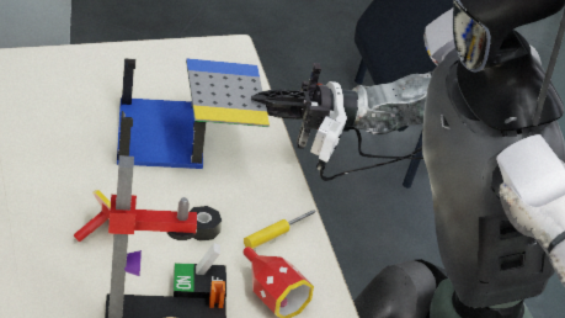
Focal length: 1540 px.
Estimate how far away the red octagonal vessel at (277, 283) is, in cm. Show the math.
True span ≈ 10.8 cm
Opposite edges: (243, 249), (303, 309)
Apparent span = √((303 − 243)² + (309 − 249)²) = 85 px
Depth = focal length × true span ÷ apparent span = 1540 × 10.8 ÷ 85 = 195.7 cm
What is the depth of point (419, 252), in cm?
316.7
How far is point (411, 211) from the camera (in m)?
3.27
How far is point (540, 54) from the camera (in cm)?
383.7
